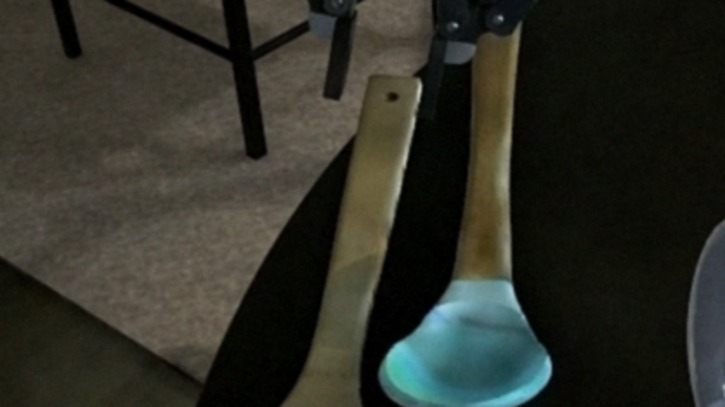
The surface at (77, 116) — depth?
[A] 1.97 meters
[B] 0.90 meters
Answer: A
So how far away from us is the teal headed spoon located at (493, 348) in this picture?
[A] 0.12 meters
[B] 0.06 meters
[C] 0.44 meters
[D] 0.23 meters
Answer: C
Please tell me the depth of the dining chair located at (252, 111) as seen from the camera.
[A] 0.90 meters
[B] 3.52 meters
[C] 6.94 meters
[D] 1.78 meters
Answer: D
How far back from the lens is the surface at (323, 71)?
[A] 2.01 meters
[B] 4.37 meters
Answer: A
what depth is the surface at (143, 361) at
[A] 4.05 meters
[B] 1.54 meters
[C] 2.50 meters
[D] 6.56 meters
Answer: B
What's the camera's distance to the surface at (167, 212)?
[A] 2.72 meters
[B] 1.76 meters
Answer: B
